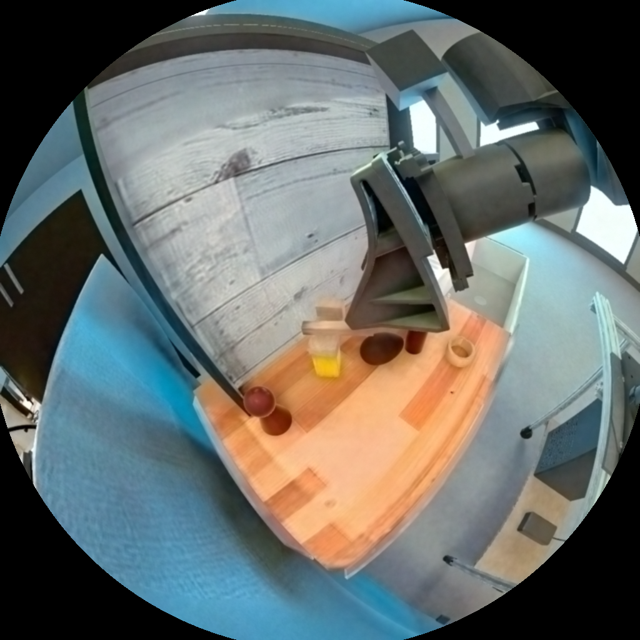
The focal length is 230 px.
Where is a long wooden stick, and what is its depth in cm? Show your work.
Position in the image: (328, 329)
Edges: (301, 327), (373, 329)
Span in the image = √((373 - 301)² + (329 - 327)²) = 72 px
Physical span ≈ 7.0 cm
Depth = focal length × physical span / span in the image = 230 × 7.0 / 72 = 22.4 cm
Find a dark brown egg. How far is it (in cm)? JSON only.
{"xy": [387, 341], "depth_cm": 25.6}
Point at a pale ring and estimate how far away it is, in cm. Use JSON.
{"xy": [455, 339], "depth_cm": 26.8}
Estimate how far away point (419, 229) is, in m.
0.09
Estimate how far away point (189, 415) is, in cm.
35.9
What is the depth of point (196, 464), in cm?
24.0
